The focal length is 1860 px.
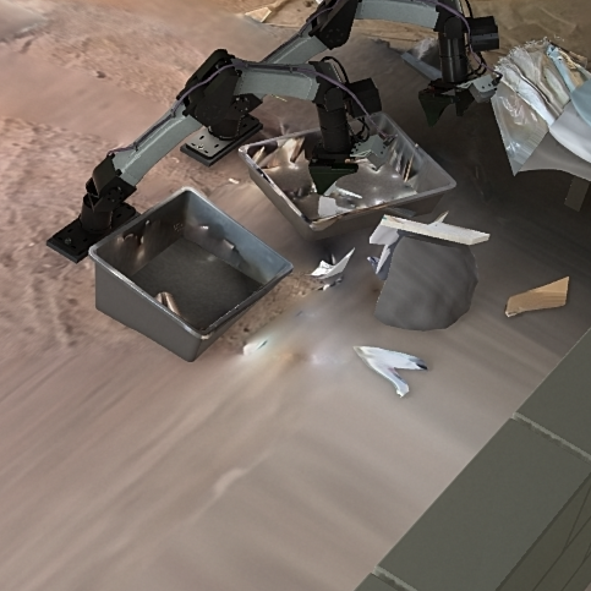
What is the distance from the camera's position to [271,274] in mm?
3785

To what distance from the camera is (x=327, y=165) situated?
380.0 centimetres

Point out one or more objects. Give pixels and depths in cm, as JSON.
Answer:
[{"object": "gray bin", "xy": [201, 234], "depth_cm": 384.0}, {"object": "white v-shaped scrap", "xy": [387, 360], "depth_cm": 369.9}, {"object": "white slab", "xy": [442, 233], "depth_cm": 372.0}]

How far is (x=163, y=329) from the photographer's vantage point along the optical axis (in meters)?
3.560

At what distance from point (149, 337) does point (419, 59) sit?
1.230m

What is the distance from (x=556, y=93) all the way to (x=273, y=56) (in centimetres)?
64.9

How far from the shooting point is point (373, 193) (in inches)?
160.18

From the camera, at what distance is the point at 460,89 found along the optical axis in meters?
3.994

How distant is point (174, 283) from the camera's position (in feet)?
12.261

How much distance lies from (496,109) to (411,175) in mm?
245

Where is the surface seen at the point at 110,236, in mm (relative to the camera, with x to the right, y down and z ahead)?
(-358, -114, 3612)

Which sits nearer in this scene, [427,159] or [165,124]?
[165,124]

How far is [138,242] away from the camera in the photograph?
12.172 feet

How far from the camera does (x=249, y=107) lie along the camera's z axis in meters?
4.029

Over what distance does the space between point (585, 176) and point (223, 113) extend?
0.878 meters

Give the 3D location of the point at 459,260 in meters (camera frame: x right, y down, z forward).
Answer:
(0.330, -0.071, 3.754)

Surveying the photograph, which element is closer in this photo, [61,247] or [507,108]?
[61,247]

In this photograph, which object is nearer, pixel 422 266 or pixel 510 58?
pixel 422 266
